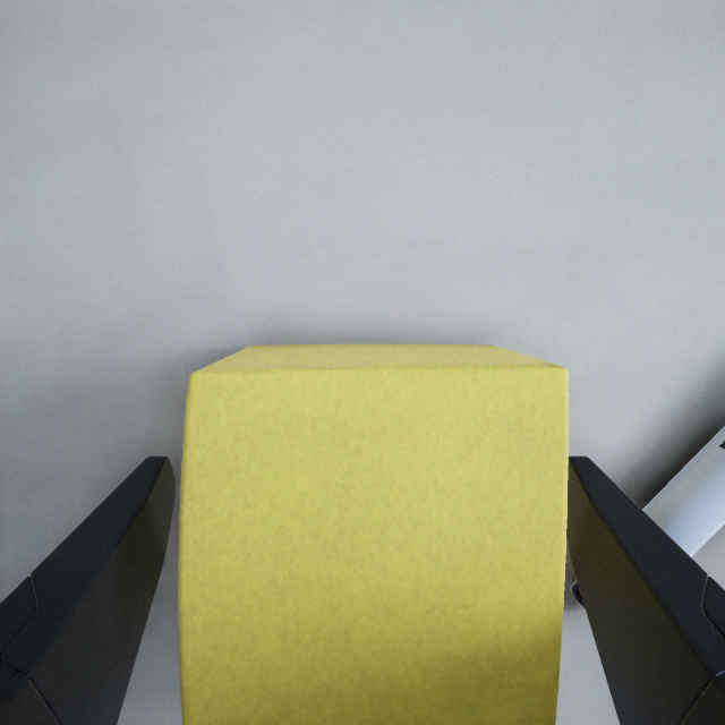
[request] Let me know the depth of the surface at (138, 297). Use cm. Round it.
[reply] 15
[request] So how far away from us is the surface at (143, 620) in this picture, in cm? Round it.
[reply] 12
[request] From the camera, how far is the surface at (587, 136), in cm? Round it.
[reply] 15
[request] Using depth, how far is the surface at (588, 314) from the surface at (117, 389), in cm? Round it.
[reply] 12
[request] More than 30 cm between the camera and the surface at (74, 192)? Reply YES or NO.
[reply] NO
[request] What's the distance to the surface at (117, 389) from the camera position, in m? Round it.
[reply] 0.16
